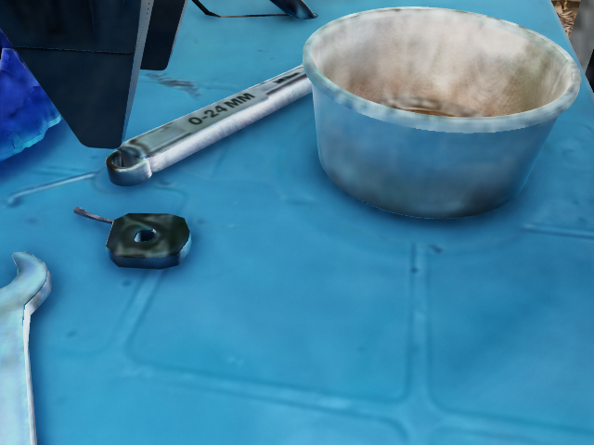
Estimate the camera's range to the white bowl at column 392, row 138. -> 21 cm
Of point column 393, row 57 and point column 410, row 277, is the latter farther from the camera? Answer yes or no. -> No
Tell me which of point column 483, row 262 and point column 127, row 16 sits nearer to the lens. -> Point column 127, row 16
Next: depth of point column 435, row 38 minus depth of point column 342, row 133. -> 6 cm
Depth to point column 325, row 335, please. -> 19 cm
